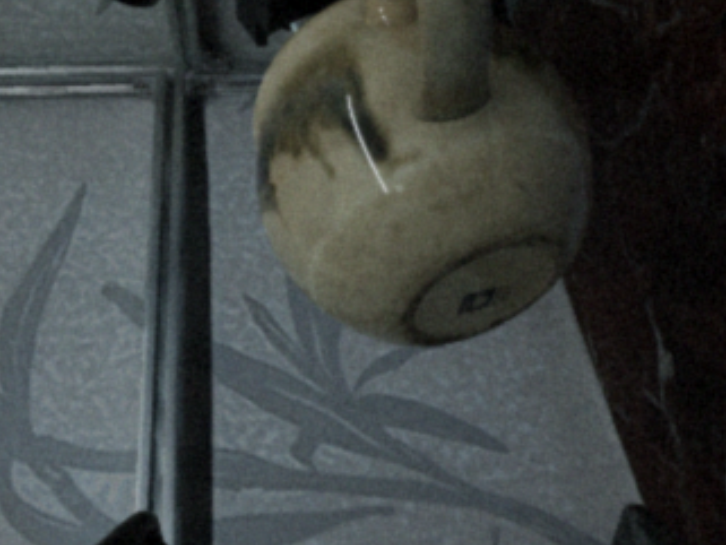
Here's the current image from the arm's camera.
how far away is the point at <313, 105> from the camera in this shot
181 mm

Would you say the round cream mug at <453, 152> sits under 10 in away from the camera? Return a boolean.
true

